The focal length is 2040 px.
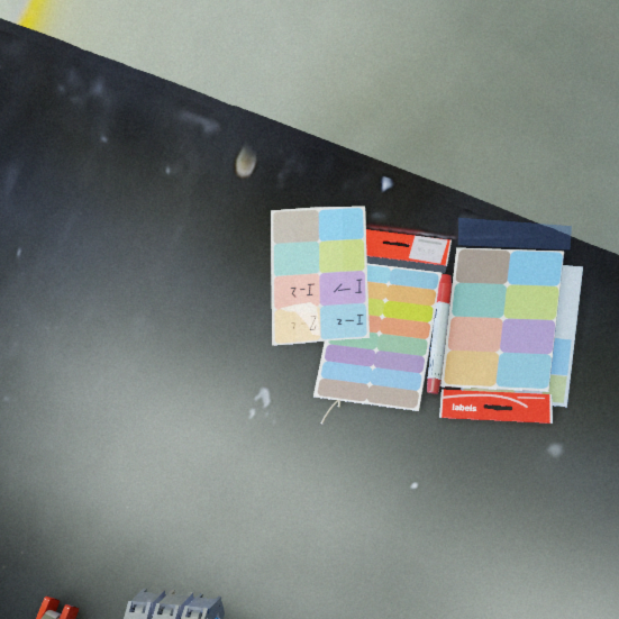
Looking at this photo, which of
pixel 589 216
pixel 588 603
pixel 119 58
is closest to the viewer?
pixel 588 603

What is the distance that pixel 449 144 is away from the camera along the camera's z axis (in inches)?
132.85

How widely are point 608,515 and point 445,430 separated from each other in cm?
22.2

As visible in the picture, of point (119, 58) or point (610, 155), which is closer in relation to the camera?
point (610, 155)

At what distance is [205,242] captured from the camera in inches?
103.04

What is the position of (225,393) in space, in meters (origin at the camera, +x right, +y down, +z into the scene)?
(-0.106, 0.106, 2.564)

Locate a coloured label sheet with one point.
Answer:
(321,305)

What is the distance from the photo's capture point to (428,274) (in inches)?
99.62

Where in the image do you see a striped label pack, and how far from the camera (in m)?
[387,364], 2.517 m

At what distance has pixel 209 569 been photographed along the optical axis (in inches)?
99.07

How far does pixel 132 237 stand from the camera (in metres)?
2.643

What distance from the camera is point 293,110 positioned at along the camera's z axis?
11.337 feet

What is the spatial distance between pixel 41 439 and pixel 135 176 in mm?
363

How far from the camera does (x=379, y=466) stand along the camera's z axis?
2494mm

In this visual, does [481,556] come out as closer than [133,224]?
Yes

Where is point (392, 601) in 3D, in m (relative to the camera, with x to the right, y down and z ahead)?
(0.100, 0.350, 2.452)

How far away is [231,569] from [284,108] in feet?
3.801

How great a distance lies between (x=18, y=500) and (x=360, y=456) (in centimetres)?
44.7

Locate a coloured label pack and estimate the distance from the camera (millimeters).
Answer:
(495, 334), 2491 millimeters

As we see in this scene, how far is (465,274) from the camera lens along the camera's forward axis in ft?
8.258
